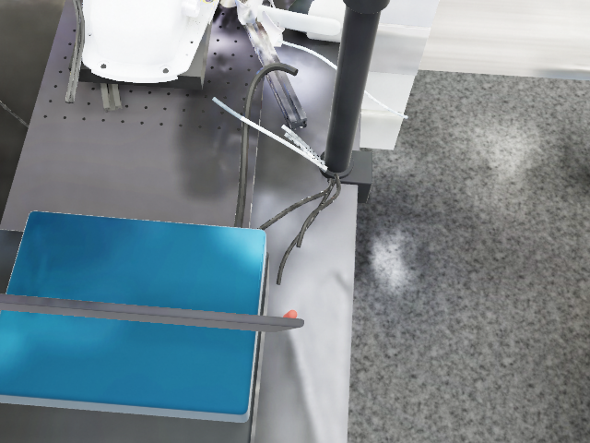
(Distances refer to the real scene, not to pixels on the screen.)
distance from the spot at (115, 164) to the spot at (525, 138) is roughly 1.30 m
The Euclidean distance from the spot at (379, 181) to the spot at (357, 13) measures 1.14 m.
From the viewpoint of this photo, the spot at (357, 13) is 0.59 m away.
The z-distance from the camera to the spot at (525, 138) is 1.80 m.
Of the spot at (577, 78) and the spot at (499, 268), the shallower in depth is the spot at (499, 268).
